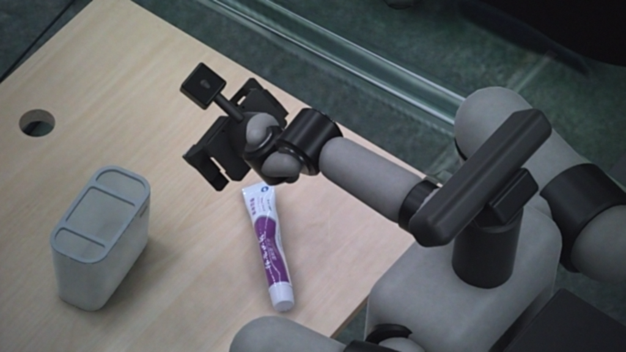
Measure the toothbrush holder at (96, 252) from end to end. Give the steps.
Physical span ≈ 18.4 cm
Endpoints: (59, 296), (142, 176)
Apparent span = sqrt((142 - 59)^2 + (296 - 176)^2) = 146 px
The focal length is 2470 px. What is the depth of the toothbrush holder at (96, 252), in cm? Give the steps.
Depth = focal length * physical span / apparent span = 2470 * 18.4 / 146 = 311.3 cm
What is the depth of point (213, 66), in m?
3.39
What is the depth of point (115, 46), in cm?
340.6
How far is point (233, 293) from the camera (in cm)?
315.6
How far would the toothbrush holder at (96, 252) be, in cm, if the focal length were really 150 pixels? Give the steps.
Depth = focal length * physical span / apparent span = 150 * 18.4 / 146 = 18.9 cm
